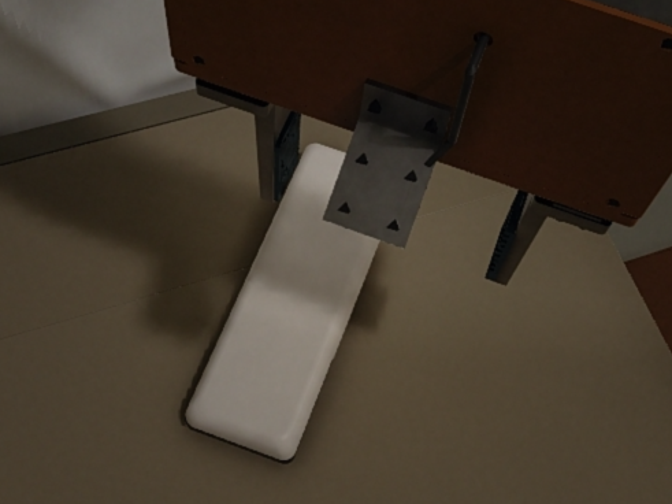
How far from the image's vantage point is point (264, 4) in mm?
289

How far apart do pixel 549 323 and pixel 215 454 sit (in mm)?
182

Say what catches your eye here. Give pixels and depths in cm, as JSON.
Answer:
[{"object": "white air conditioner remote", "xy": [251, 389], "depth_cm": 47.8}]

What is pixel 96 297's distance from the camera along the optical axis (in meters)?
0.517

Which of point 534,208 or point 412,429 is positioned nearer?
point 534,208

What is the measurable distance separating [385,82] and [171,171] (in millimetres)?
275

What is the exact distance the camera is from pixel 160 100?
574mm

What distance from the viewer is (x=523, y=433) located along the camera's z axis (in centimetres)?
49.5

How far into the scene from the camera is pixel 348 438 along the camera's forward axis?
0.490 metres

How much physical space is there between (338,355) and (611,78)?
10.74 inches

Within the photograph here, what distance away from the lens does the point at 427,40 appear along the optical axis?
27.7 centimetres

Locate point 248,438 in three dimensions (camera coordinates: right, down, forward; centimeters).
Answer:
(-4.1, 8.7, 47.1)

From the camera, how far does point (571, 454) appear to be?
1.614 ft

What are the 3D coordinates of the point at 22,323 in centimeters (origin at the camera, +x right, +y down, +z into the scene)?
(-15.7, 3.6, 50.9)

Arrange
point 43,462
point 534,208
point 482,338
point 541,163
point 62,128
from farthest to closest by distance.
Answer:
point 62,128
point 482,338
point 43,462
point 534,208
point 541,163

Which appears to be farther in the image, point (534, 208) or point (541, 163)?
point (534, 208)

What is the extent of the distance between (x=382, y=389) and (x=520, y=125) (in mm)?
235

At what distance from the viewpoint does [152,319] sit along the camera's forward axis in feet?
1.682
